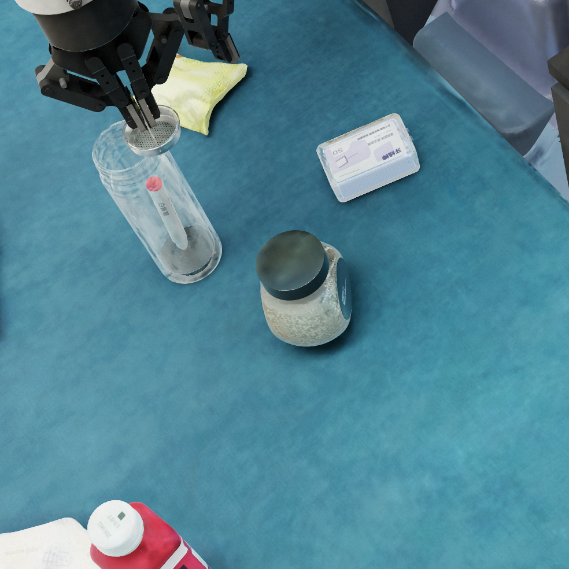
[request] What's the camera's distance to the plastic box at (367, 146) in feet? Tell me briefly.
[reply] 4.4 ft or so.
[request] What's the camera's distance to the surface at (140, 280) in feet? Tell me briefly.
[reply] 4.5 ft or so.
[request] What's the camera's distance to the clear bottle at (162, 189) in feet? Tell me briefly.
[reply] 4.1 ft or so.
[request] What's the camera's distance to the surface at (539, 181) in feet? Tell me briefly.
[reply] 4.3 ft or so.
